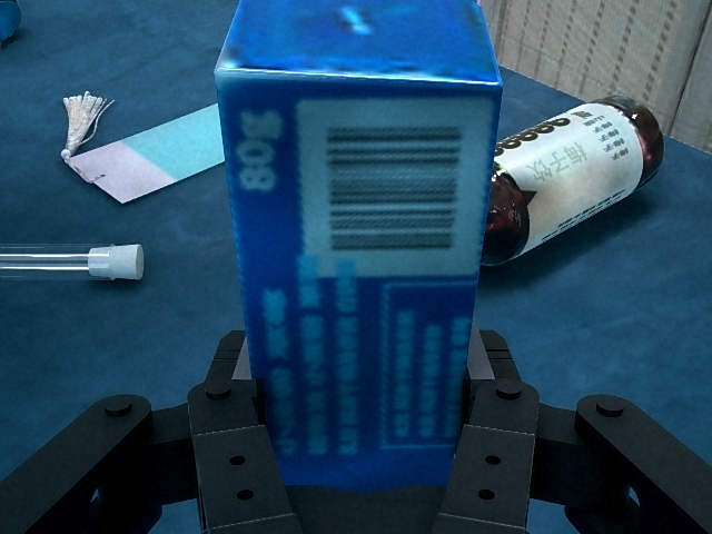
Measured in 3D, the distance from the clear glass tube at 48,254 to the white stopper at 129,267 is 4.5cm.
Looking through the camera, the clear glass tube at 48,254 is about 43.7cm away.
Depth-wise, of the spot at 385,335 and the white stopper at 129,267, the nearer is the spot at 385,335.
